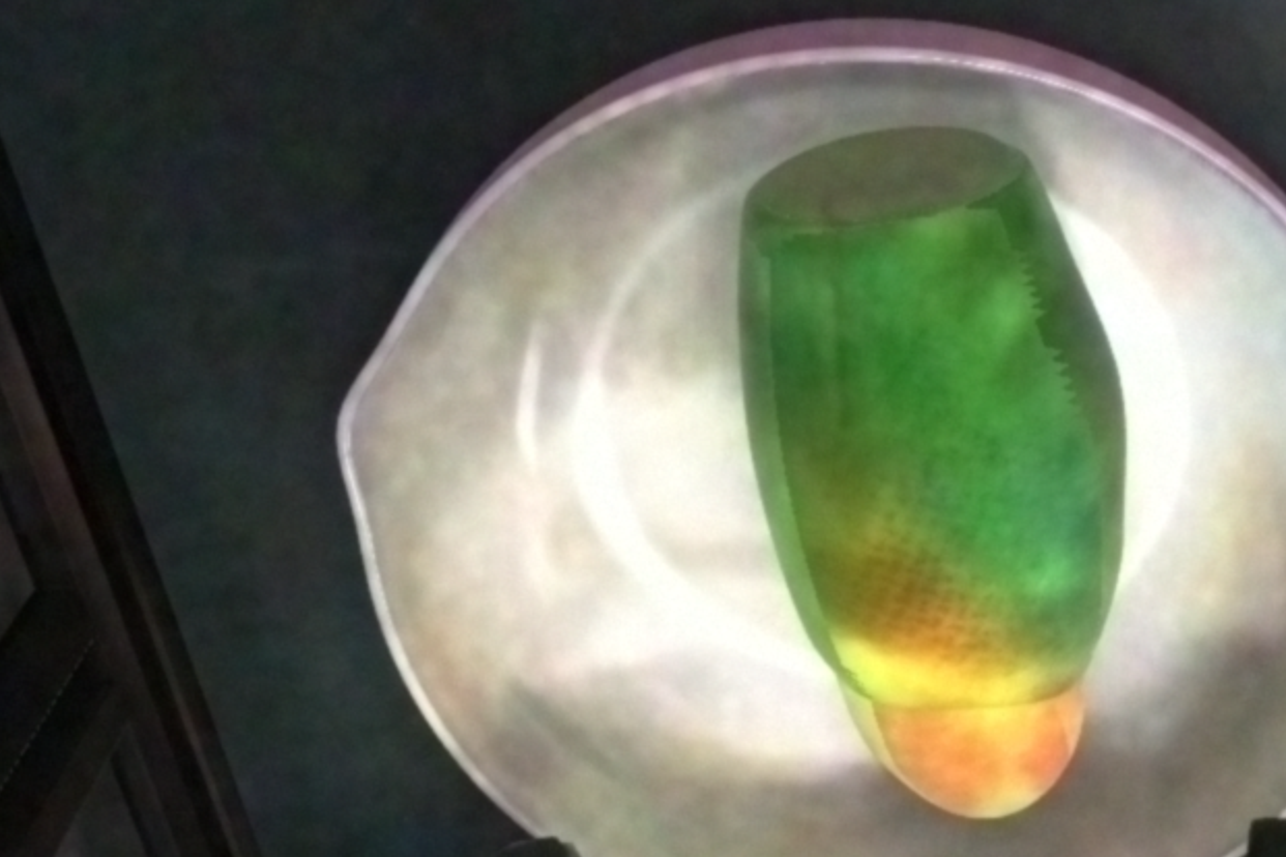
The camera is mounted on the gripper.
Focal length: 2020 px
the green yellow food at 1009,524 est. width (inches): 1.6
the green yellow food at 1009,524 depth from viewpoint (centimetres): 21.1
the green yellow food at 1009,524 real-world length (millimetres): 80
